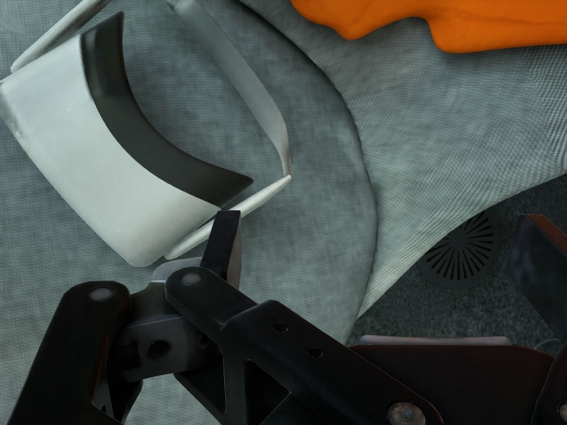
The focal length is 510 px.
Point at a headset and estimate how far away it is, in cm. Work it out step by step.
Location: (95, 141)
Endpoints: (40, 38), (199, 244)
Size in pixels = √((199 - 40)² + (244 - 38)²) = 260 px
Real size ≈ 18.6 cm
Distance from the camera = focal length × real size / size in pixels = 510 × 18.6 / 260 = 36.5 cm
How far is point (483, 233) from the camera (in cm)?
112.7
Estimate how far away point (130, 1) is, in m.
0.446
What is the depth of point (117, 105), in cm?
35.6
